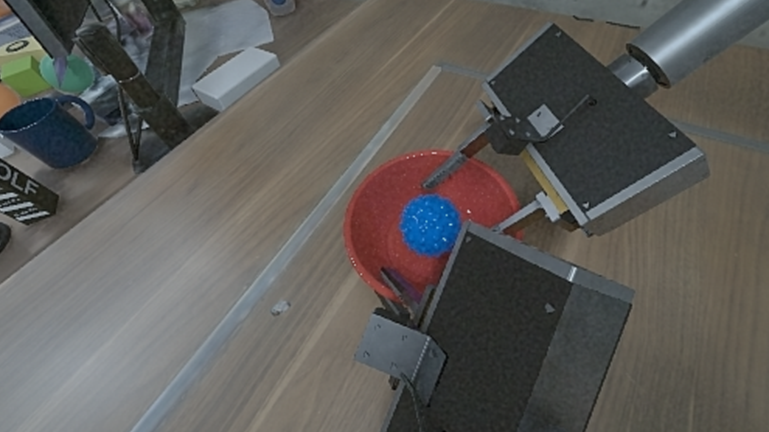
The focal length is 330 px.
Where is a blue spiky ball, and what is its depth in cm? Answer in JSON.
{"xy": [437, 229], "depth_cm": 30.2}
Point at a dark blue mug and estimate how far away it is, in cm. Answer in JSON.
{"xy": [59, 143], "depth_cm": 51.6}
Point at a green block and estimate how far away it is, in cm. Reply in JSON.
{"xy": [25, 86], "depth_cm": 68.1}
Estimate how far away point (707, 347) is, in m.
0.27
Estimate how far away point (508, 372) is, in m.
0.14
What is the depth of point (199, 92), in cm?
58.7
